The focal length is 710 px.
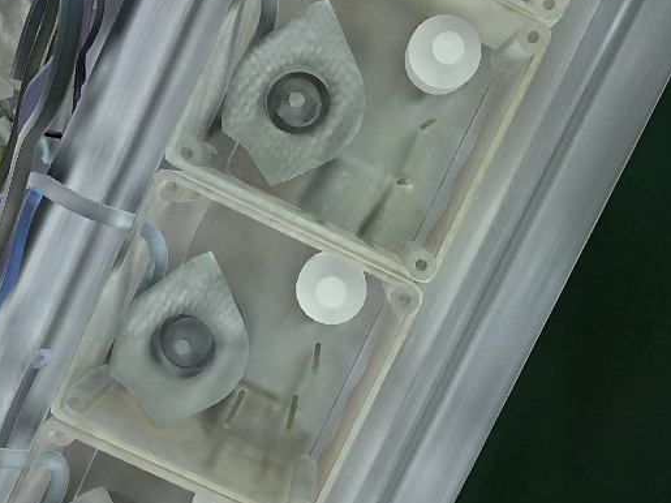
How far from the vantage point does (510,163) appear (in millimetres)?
145

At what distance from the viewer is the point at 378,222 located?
148 millimetres

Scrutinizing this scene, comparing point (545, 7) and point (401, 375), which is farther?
point (401, 375)

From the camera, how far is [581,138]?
0.145 m

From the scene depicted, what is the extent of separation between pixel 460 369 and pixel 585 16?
0.250 ft

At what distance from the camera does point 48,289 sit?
14.9 centimetres

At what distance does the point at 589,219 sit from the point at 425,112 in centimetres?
4.0

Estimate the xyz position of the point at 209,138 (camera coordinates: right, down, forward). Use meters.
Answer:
(-0.026, -0.023, 0.144)

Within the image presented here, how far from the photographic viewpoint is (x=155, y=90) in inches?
6.04

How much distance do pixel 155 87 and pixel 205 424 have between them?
73 mm

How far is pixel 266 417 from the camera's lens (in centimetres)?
15.2

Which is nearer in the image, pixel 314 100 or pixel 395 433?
pixel 314 100

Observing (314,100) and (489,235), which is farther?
(489,235)

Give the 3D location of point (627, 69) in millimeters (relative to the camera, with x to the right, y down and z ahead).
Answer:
(59, -37, 143)

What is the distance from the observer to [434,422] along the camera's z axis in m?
0.150

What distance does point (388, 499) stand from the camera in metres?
0.160

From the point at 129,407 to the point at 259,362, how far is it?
0.090 feet
